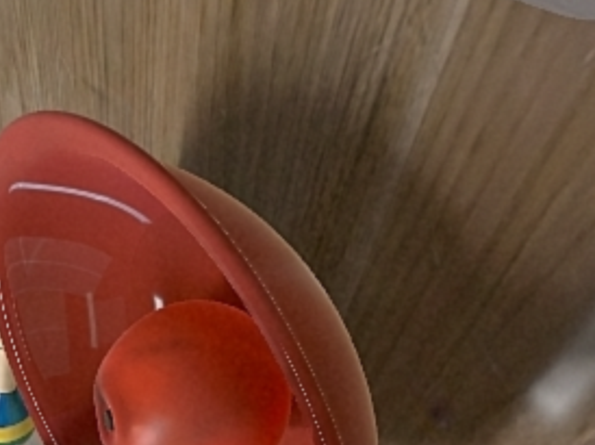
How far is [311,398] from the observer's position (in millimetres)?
76

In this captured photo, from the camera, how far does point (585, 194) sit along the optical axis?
105 mm

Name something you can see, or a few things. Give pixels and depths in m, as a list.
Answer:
- red ball shaped fruit (179, 365): 0.124 m

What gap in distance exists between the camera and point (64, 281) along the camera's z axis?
0.185 m

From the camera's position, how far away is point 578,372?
0.111 metres

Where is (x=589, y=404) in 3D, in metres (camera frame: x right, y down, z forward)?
(0.078, 0.049, 0.110)

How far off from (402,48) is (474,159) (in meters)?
0.035

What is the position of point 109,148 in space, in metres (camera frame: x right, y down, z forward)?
(-0.033, -0.012, 0.101)

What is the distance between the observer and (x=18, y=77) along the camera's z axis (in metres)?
0.324

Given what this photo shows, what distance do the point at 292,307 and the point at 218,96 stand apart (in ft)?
0.402

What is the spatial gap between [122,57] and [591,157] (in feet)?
0.654

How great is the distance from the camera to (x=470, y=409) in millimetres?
138

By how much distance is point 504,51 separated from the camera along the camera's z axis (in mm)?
114

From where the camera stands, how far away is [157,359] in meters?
0.126

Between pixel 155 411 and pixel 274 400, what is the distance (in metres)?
0.030
